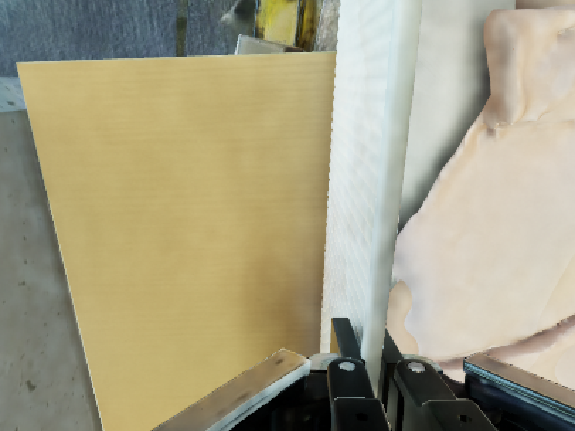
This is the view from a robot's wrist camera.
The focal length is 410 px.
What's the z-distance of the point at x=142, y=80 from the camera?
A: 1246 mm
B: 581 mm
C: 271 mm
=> C: 271 mm
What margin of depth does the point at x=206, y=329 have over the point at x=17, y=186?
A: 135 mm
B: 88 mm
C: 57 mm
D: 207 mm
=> C: 57 mm
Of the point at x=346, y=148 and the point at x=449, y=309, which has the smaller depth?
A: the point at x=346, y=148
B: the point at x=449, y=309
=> A: the point at x=346, y=148
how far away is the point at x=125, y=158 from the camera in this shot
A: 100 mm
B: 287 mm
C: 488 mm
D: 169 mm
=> B: 287 mm
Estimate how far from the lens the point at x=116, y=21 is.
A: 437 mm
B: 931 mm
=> B: 931 mm
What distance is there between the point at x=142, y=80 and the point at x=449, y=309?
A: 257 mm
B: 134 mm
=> A: 257 mm
